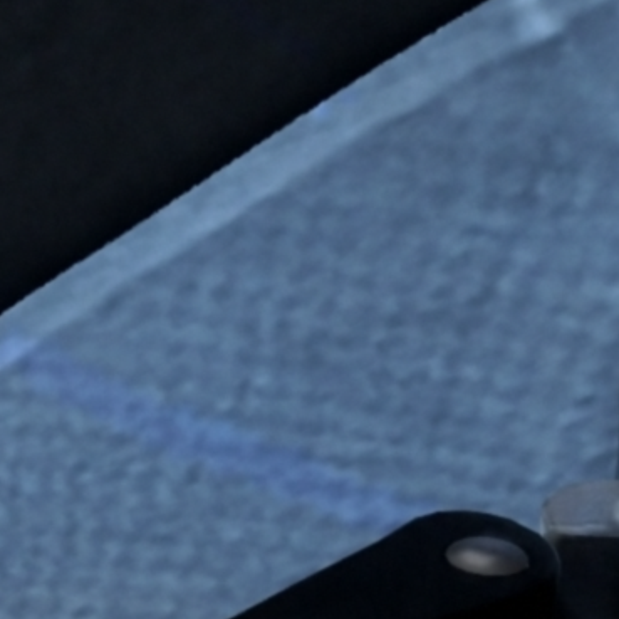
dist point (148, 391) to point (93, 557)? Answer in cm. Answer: ~2.6 centimeters.
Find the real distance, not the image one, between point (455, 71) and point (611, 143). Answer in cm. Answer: ~2.1 centimeters.
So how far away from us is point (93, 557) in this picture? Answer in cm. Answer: ~21.0 centimeters.
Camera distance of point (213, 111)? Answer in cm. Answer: ~19.4 centimeters.
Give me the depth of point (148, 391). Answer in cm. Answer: ~20.2 centimeters.
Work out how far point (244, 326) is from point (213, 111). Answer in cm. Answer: ~2.8 centimeters.
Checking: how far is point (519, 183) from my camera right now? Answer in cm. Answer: ~18.6 centimeters.
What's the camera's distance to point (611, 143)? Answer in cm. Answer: ~18.3 centimeters.
